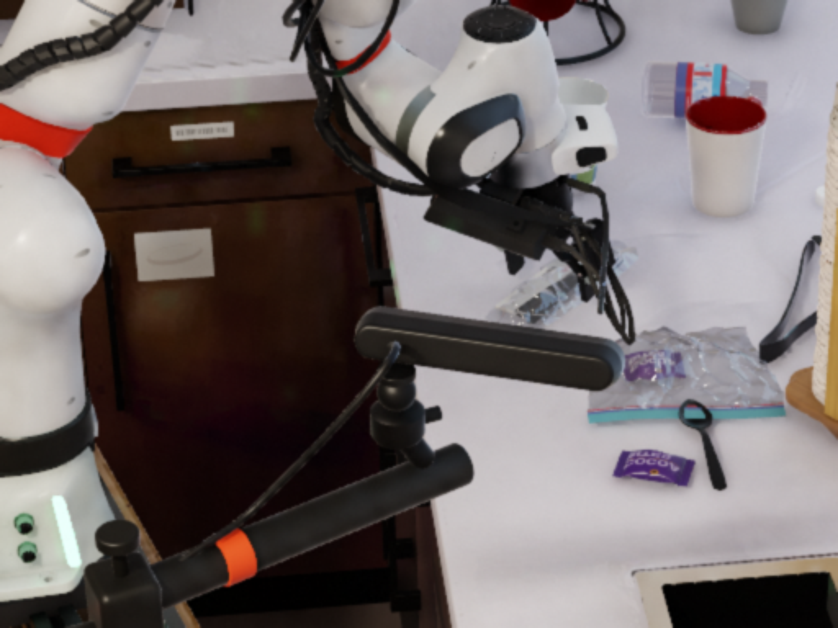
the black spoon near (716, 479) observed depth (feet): 8
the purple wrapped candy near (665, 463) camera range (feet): 8
